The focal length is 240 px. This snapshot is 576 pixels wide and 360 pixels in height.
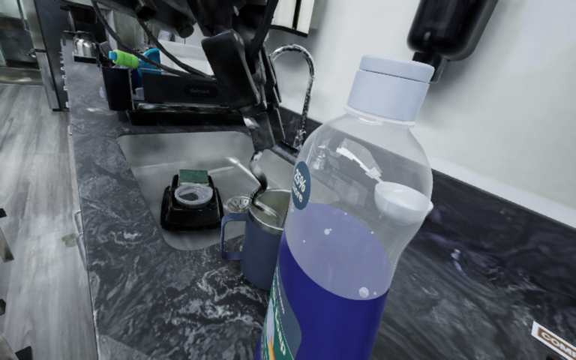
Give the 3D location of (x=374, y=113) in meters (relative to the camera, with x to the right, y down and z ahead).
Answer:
(0.034, -0.026, 0.092)

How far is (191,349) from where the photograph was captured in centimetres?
22.6

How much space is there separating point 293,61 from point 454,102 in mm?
522

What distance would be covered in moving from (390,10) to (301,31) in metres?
0.221

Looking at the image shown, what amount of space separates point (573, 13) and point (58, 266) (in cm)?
193.6

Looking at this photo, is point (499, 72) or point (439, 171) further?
point (439, 171)

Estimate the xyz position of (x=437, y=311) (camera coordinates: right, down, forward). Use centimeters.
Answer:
(20.1, 17.7, 31.7)

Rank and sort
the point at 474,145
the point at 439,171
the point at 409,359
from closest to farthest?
the point at 409,359 → the point at 474,145 → the point at 439,171

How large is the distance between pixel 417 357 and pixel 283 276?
236mm

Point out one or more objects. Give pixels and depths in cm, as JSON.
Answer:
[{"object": "clear lid", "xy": [193, 193], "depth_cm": 60.1}, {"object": "black container", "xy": [181, 221], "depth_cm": 56.1}, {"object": "curved metal utensil", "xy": [260, 190], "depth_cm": 27.8}, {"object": "black dish rack", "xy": [207, 91], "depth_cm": 79.4}, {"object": "cutlery caddy", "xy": [118, 94], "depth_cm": 67.0}]

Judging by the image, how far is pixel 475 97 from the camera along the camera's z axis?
456 mm

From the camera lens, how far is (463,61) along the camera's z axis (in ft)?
1.515

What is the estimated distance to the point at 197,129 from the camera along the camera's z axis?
0.800m

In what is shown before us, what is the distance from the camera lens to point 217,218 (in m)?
0.604

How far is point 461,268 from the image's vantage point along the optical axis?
404mm

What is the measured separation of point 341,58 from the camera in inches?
26.19

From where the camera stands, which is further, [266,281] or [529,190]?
[529,190]

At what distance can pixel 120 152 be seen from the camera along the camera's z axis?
1.807 feet
